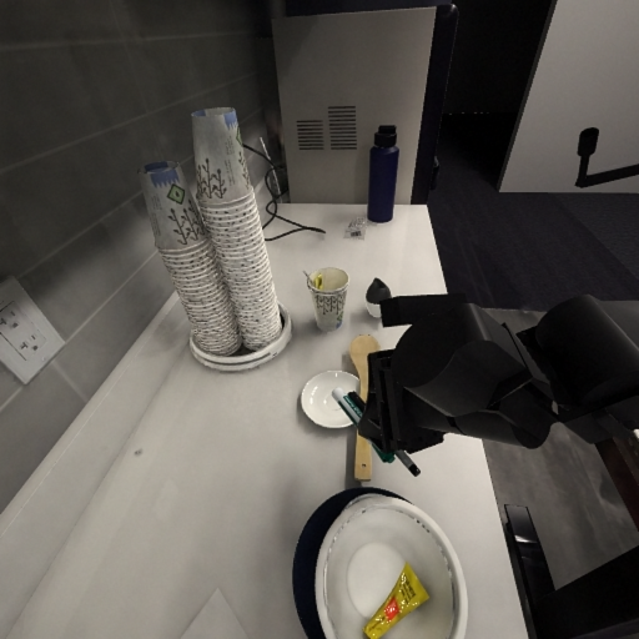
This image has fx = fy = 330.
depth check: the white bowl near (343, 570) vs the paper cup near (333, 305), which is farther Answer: the paper cup
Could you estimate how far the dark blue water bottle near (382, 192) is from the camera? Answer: 1082 mm
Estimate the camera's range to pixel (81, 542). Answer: 461 mm
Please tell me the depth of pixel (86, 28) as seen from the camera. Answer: 472 mm
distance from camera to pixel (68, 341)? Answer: 471 mm
